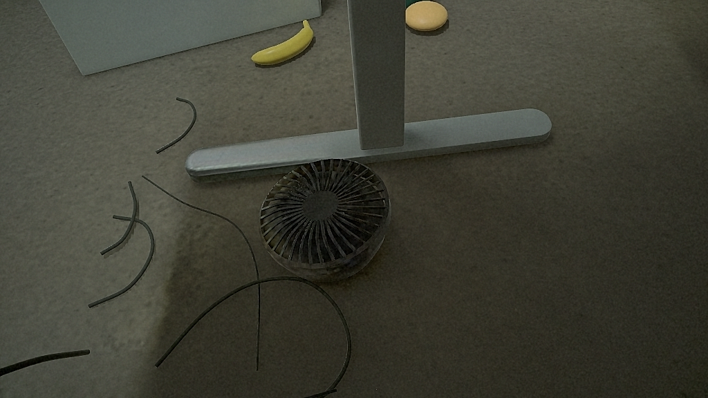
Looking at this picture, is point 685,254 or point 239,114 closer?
point 685,254

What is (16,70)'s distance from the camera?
122.8 centimetres

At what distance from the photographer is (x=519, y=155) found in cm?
96.6

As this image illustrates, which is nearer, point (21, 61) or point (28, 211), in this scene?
point (28, 211)

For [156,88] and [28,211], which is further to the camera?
[156,88]

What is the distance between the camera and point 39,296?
2.783 ft

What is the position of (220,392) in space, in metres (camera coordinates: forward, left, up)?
(0.734, 0.183, -0.266)

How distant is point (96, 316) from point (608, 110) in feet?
3.184

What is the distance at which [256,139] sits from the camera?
3.395 feet

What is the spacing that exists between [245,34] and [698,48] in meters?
0.987

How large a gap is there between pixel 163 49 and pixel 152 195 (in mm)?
419

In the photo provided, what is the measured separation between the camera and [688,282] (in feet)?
2.587

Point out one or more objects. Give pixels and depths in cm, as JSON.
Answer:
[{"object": "floor fan", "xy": [325, 211], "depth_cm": 80.4}, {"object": "toy banana", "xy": [297, 41], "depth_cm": 116.9}]

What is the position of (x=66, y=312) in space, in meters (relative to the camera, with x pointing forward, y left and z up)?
(0.827, 0.446, -0.176)

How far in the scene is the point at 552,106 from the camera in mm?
1039

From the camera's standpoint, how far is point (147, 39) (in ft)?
3.864

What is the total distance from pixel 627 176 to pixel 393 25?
1.613 ft

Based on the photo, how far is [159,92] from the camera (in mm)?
1144
